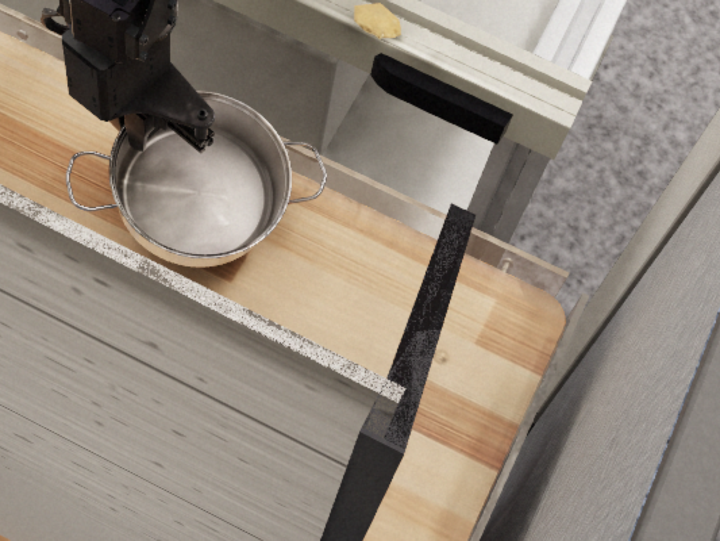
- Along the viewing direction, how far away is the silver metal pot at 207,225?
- About 73.9 centimeters
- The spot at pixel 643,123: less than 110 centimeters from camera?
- No
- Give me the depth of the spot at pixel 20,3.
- About 116.7 centimeters
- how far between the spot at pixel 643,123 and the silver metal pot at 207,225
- About 84.0 centimeters
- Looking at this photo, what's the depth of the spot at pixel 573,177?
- About 142.5 centimeters
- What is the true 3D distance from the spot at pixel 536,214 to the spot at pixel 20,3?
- About 56.2 centimeters
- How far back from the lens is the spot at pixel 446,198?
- About 117.3 centimeters
